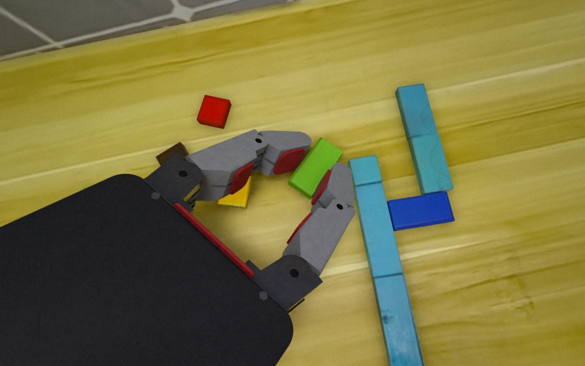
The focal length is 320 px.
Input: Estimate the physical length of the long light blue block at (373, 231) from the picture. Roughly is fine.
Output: I make the long light blue block at (373, 231) about 9 cm.
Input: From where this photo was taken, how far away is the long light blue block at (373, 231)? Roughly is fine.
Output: Around 30 cm.
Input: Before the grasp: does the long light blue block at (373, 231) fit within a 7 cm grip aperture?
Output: yes
